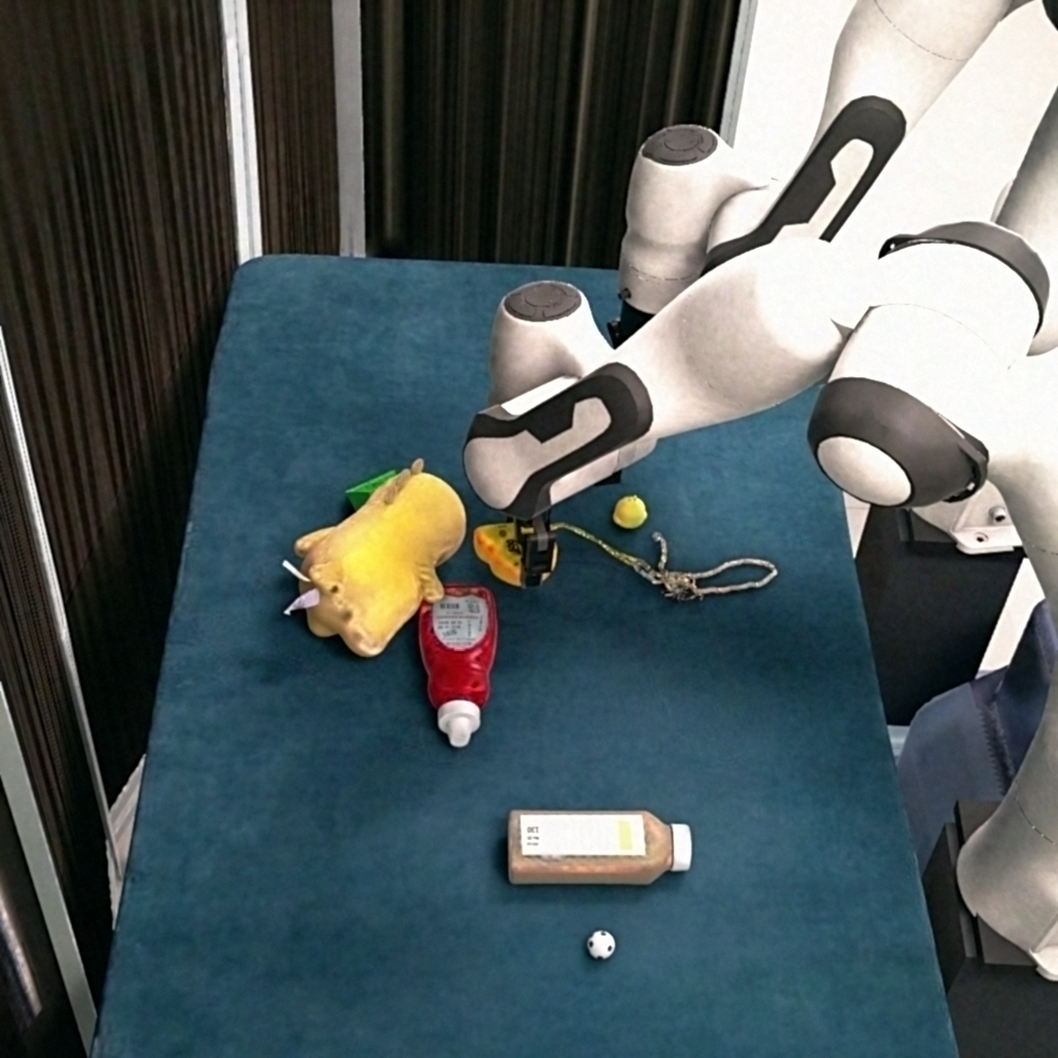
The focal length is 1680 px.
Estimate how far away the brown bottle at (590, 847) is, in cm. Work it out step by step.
Physical size: about 6.4 cm
Opposite edges: (590, 883), (591, 811)
Size in pixels = sqrt((591 - 590)^2 + (883 - 811)^2) = 72 px
Distance = focal length * physical size / size in pixels = 1680 * 6.4 / 72 = 149.3 cm
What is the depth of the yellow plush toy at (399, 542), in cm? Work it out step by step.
Physical size: about 19.8 cm
Opposite edges: (308, 623), (455, 493)
Size in pixels = sqrt((455 - 308)^2 + (623 - 493)^2) = 196 px
Distance = focal length * physical size / size in pixels = 1680 * 19.8 / 196 = 169.7 cm
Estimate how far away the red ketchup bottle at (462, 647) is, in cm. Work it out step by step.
Physical size: about 7.3 cm
Opposite edges: (420, 647), (494, 647)
Size in pixels = 494 - 420 = 74 px
Distance = focal length * physical size / size in pixels = 1680 * 7.3 / 74 = 165.7 cm
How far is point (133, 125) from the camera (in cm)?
178.8
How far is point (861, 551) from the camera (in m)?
2.03
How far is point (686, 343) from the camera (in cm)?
122.3
